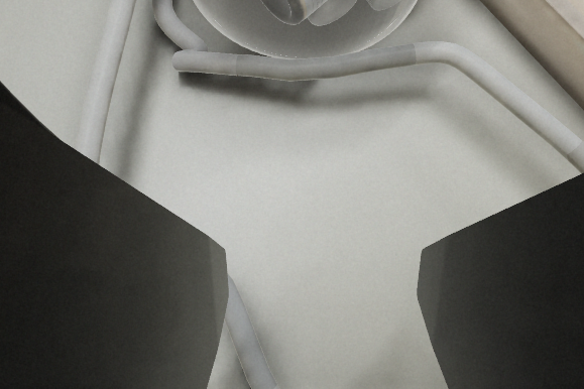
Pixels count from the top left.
Input: I'd like to know the vertical offset, gripper frame, from my fingers' line to the spot at (x=565, y=11).
Output: 37 millimetres up
Input: Please say if the spot at (x=565, y=11) is on the left or right of the tool.
Output: Right
Input: In the direction the fingers point, how far is the spot at (x=73, y=127) ahead of the jaws?
Output: 84 millimetres
